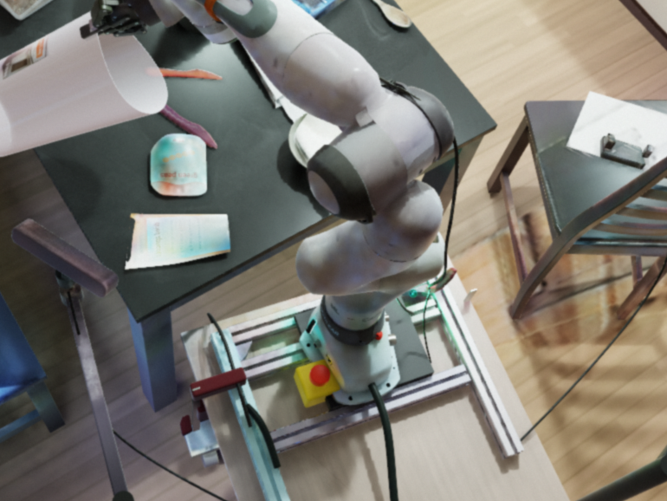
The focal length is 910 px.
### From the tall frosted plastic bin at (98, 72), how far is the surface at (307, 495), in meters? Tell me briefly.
approx 0.87 metres

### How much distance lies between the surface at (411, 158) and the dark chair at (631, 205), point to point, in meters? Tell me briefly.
Best guess: 1.09 metres.

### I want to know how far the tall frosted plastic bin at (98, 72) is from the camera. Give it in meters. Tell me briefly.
Roughly 1.58 metres.

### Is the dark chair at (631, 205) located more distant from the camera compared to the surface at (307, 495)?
Yep

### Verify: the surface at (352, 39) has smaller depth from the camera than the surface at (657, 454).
Yep

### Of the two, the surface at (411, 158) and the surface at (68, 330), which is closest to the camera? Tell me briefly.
The nearer one is the surface at (411, 158).

